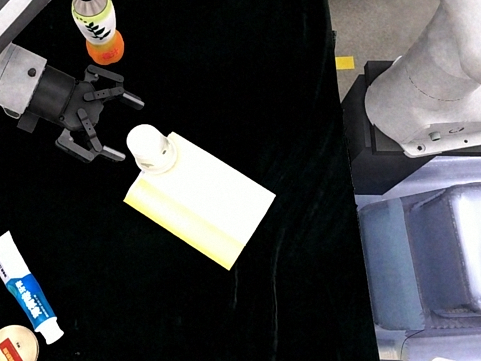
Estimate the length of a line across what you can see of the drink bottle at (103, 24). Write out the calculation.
Physical size ≈ 5.9 cm
Edge pixels: (82, 32), (115, 21)
Size in pixels = √((115 - 82)² + (32 - 21)²) = 35 px
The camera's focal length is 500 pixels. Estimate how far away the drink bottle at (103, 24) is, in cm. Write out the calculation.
Distance = focal length × physical size / size in pixels = 500 × 5.9 / 35 = 84.3 cm
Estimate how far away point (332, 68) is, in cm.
91.9
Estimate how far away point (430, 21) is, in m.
0.67
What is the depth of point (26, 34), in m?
0.96
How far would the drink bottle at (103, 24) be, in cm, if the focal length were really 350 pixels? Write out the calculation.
Distance = focal length × physical size / size in pixels = 350 × 5.9 / 35 = 59.0 cm
